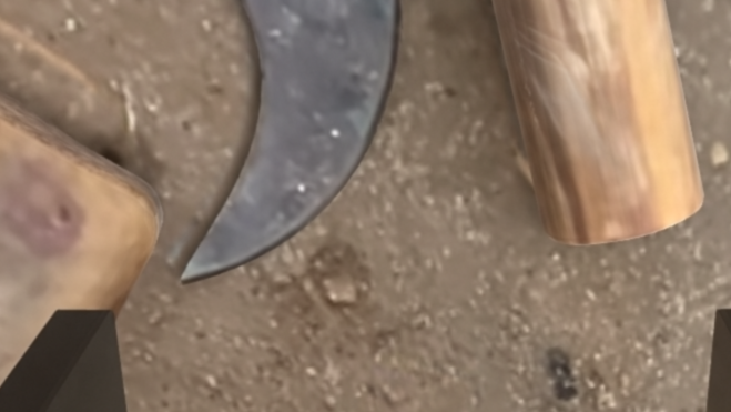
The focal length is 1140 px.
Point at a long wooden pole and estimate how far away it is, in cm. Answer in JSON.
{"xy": [579, 76], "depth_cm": 41.9}
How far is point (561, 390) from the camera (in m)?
0.529
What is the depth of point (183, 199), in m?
0.491
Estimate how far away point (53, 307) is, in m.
0.451
